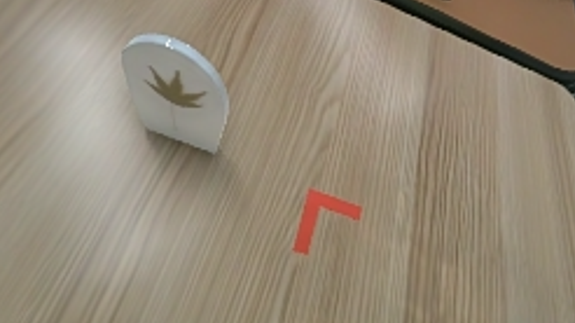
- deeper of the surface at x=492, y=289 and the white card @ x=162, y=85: surface at x=492, y=289
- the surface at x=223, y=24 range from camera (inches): 11.7
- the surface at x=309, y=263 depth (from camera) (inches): 9.8
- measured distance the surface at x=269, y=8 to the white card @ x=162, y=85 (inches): 6.2
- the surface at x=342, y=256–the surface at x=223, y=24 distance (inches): 8.0
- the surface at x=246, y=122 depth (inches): 10.7
